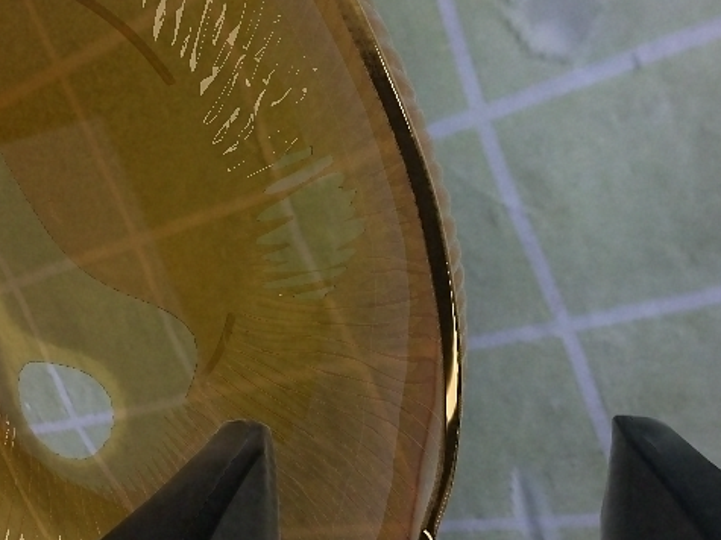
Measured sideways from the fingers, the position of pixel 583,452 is 3 cm right.
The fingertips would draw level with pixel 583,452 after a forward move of 5 cm.
